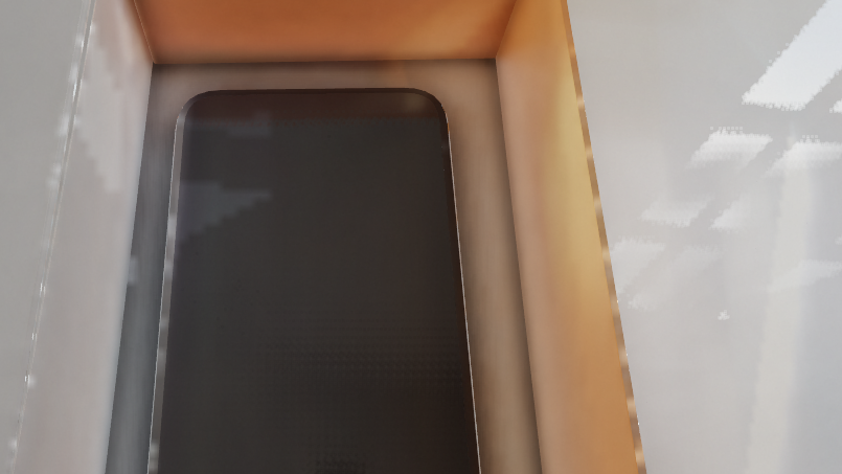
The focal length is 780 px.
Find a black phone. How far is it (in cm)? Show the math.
Position in the image: (353, 428)
Edge pixels: (153, 397), (473, 397)
Apparent size = 473 - 153 = 320 px
Physical size ≈ 8.3 cm
Depth = focal length * physical size / apparent size = 780 * 8.3 / 320 = 20.2 cm
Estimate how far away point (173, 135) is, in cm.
24.7
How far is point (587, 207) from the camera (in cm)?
17.3
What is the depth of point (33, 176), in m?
0.168
